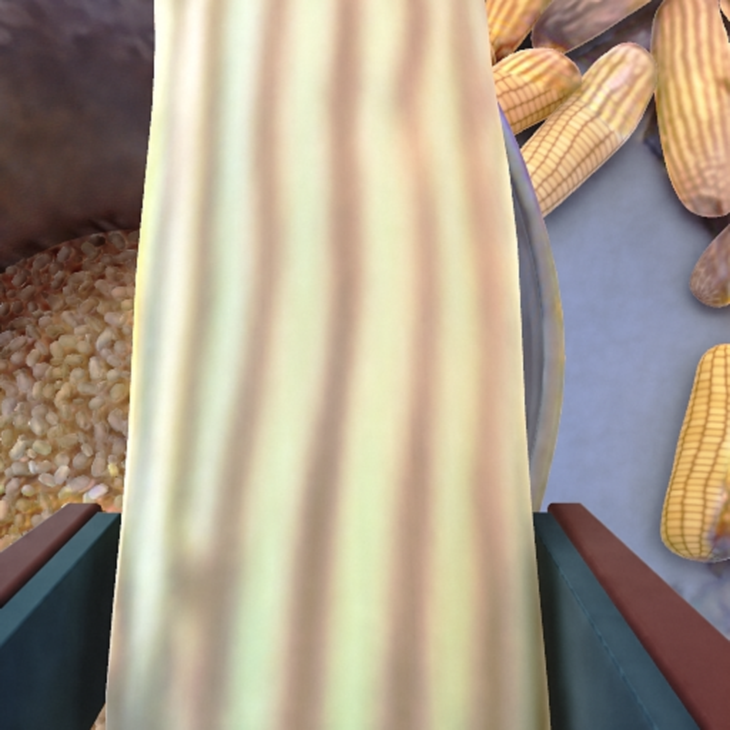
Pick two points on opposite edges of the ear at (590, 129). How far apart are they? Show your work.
Actual size ≈ 4.9 cm
Edges: (560, 104), (616, 151)
Size in pixels = √((616 - 560)² + (151 - 104)²) = 73 px
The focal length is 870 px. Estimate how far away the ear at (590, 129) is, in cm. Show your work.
Depth = focal length × actual size / size in pixels = 870 × 4.9 / 73 = 58.4 cm
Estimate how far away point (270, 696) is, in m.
0.08
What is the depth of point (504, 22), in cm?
60.0
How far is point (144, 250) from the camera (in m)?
0.10
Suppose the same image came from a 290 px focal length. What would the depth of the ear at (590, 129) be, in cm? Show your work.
Depth = focal length × actual size / size in pixels = 290 × 4.9 / 73 = 19.5 cm
